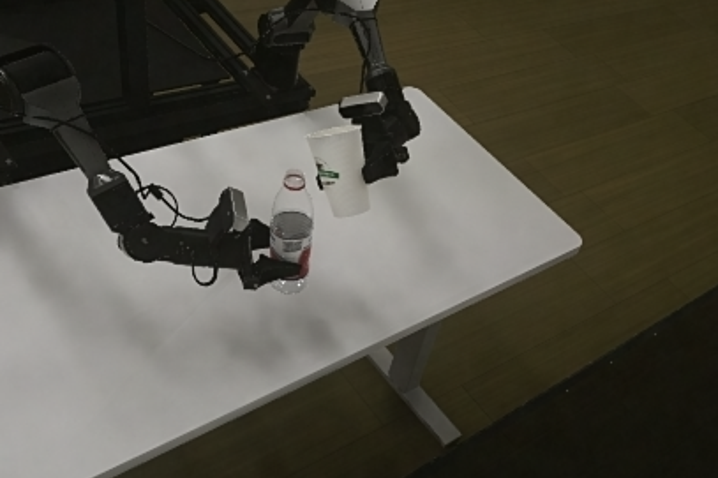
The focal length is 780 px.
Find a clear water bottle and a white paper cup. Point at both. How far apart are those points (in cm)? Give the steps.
Clear water bottle: pixel (283, 240), depth ≈ 116.6 cm
White paper cup: pixel (344, 166), depth ≈ 110.1 cm
Offset across the image ≈ 14.1 cm
Depth offset = 116.6 - 110.1 = 6.5 cm
Total distance = √(offset across the image² + depth offset²) = √(14.1² + 6.5²) = 15.5 cm
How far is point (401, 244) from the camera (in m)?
1.50
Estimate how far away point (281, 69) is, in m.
1.61
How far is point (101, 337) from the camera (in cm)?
119.5
